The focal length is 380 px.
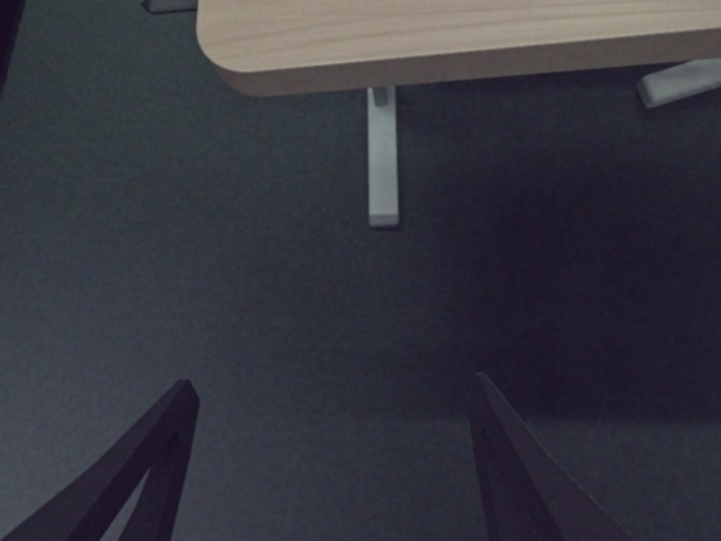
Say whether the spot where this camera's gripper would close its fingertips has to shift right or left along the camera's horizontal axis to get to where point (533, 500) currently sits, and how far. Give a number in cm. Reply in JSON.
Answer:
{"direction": "right", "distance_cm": 4.6}

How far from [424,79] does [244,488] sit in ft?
2.658

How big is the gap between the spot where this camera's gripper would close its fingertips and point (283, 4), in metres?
0.145

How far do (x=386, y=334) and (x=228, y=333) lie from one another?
329mm

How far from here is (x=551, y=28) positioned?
0.435 feet

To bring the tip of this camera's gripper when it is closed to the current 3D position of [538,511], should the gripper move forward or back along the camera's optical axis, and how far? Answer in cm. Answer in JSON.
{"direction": "back", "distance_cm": 4.4}

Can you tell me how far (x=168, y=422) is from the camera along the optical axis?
10.6cm

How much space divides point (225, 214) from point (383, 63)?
2.506 feet

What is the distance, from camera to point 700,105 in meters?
0.751

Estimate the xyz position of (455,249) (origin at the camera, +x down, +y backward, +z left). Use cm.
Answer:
(-4.2, -76.4, -19.1)

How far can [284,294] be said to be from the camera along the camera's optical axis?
2.599 ft

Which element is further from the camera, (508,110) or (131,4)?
(131,4)

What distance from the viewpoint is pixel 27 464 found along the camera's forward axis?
2.624 feet

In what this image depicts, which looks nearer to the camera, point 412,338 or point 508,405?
point 508,405

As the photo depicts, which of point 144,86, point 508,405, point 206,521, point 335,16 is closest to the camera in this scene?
point 508,405

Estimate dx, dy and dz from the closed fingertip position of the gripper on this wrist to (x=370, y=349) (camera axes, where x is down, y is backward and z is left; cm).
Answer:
(12.0, -62.9, -2.9)

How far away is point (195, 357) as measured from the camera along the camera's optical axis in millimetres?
793

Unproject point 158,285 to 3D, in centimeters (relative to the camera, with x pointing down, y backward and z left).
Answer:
(3.4, -83.1, 44.2)

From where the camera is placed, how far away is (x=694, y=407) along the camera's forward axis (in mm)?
667

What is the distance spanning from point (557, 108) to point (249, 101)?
673mm

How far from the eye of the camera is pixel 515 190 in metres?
0.769

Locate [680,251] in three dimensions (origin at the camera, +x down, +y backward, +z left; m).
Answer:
(-0.036, -0.712, -0.598)

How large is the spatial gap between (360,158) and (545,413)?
0.621 meters

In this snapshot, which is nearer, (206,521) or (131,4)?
(206,521)

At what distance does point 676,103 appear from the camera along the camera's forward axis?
75.8 cm

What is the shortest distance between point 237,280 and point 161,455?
728 mm

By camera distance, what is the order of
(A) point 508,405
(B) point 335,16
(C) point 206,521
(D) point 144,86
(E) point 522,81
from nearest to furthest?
(A) point 508,405 < (B) point 335,16 < (C) point 206,521 < (E) point 522,81 < (D) point 144,86
